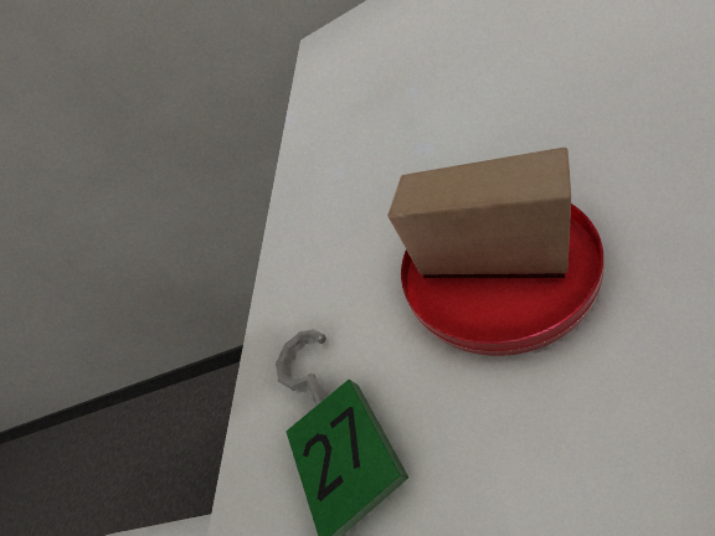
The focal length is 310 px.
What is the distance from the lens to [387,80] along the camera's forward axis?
0.814 feet

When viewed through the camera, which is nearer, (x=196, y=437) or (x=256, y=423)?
(x=256, y=423)

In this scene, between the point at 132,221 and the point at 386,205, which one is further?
the point at 132,221

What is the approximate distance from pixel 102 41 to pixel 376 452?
2.145ft

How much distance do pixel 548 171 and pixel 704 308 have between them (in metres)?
0.056

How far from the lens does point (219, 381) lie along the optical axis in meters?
1.215

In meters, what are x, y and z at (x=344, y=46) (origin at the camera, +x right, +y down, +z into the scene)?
(-0.011, -0.251, 0.357)

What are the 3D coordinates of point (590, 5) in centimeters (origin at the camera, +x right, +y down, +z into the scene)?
(14.3, -15.9, 17.8)

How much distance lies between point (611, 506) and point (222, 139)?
0.670 m

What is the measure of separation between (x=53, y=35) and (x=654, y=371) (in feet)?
2.375

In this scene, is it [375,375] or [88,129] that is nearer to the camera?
[375,375]

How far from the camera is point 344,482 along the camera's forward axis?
8.5cm

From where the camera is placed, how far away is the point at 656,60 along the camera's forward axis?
128mm

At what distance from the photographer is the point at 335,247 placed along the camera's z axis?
15.7 centimetres

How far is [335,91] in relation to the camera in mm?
286

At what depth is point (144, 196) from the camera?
67.7 centimetres

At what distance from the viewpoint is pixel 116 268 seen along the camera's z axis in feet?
2.719
